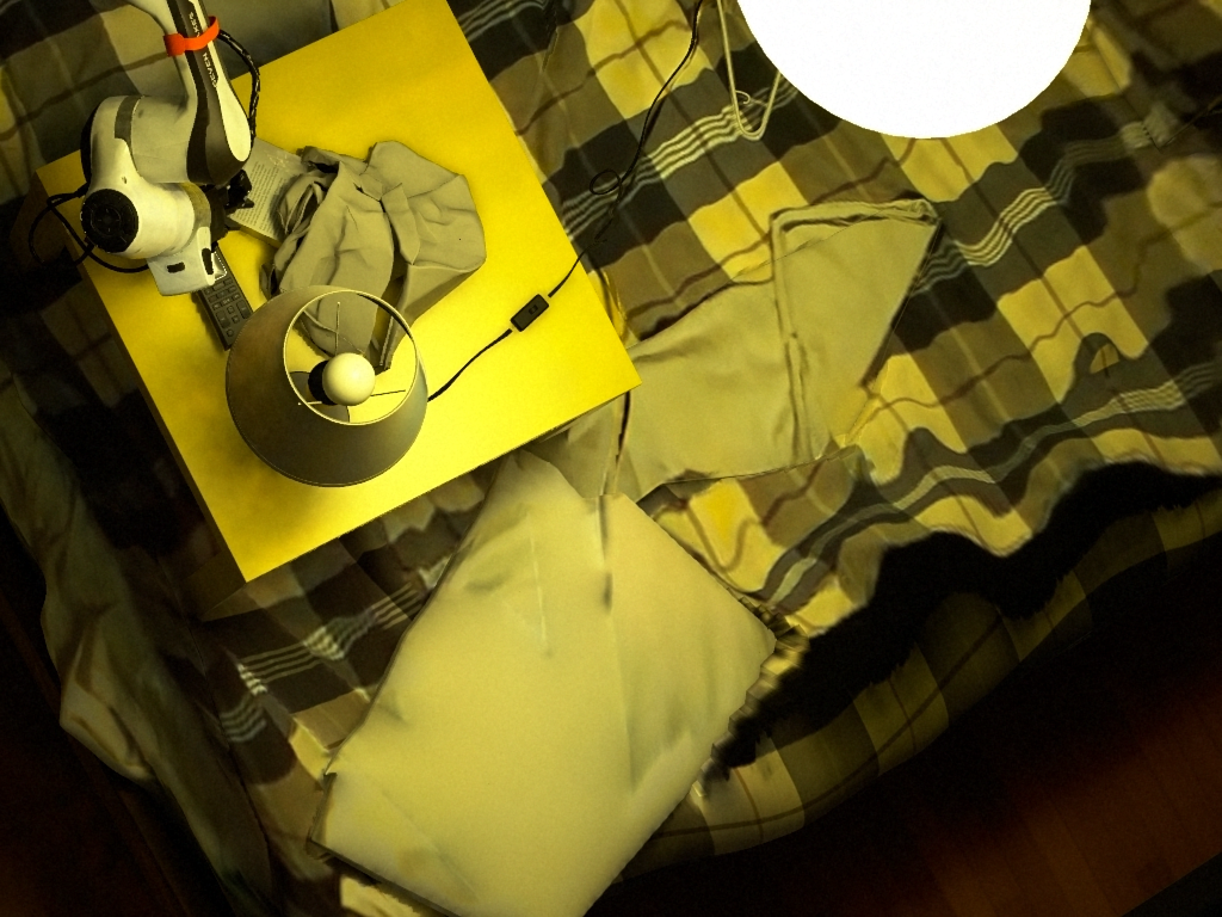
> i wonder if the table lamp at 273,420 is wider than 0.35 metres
No
